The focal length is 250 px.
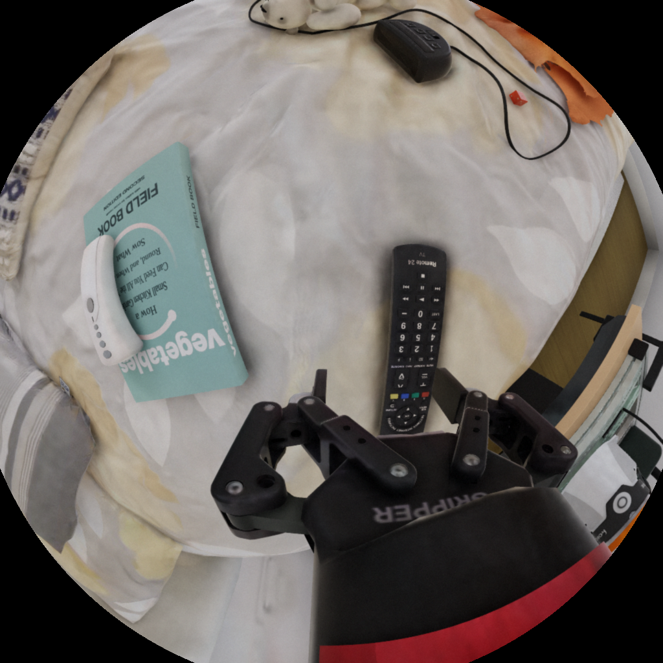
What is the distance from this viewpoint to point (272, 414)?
3.97 inches

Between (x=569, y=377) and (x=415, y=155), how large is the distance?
173.3 centimetres

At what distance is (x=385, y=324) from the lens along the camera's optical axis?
0.724 feet

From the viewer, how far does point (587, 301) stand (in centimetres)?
89.9

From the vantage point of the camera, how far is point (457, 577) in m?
0.020

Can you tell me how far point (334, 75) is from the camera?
0.494ft

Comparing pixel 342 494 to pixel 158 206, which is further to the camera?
pixel 158 206

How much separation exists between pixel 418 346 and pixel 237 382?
164mm

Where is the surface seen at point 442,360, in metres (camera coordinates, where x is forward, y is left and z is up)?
(0.222, -0.108, -0.029)

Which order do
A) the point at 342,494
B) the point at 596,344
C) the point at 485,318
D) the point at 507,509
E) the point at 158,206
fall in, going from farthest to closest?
the point at 596,344 → the point at 485,318 → the point at 158,206 → the point at 342,494 → the point at 507,509

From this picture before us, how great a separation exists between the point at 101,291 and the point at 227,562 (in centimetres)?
92.3

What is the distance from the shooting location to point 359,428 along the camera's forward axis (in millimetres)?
86

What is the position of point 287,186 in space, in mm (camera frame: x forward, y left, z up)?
(177, 36, 119)

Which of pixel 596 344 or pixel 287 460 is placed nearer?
pixel 287 460

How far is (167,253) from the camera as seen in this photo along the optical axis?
177 millimetres

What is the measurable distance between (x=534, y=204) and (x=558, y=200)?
0.048 metres

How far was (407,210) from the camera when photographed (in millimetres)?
196
